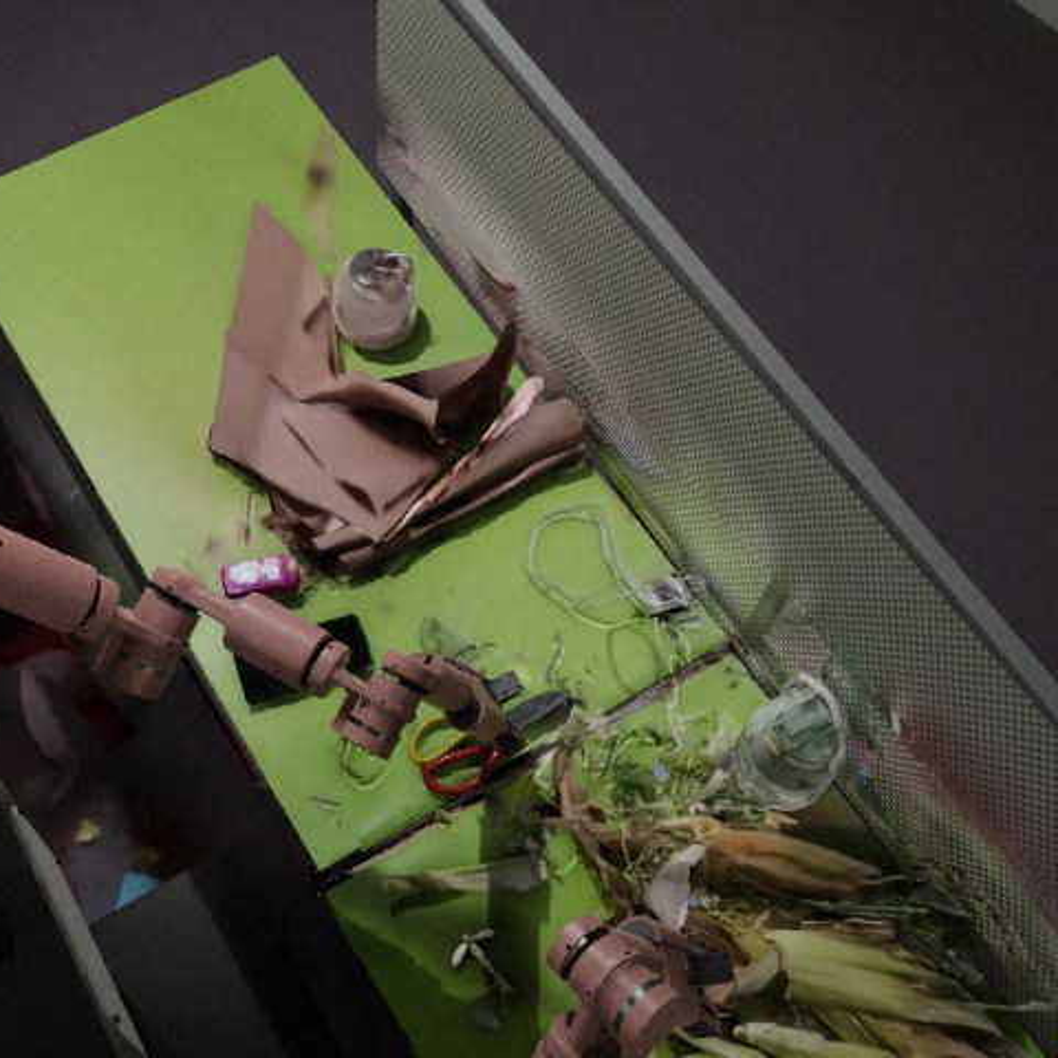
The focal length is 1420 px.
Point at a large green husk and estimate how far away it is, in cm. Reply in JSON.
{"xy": [878, 984], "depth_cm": 150.3}
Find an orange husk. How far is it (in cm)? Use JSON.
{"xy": [768, 856], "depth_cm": 159.3}
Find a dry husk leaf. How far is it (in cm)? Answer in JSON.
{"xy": [640, 838], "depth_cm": 163.4}
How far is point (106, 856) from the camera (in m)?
2.527
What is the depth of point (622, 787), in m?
1.676
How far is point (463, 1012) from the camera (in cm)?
158.4
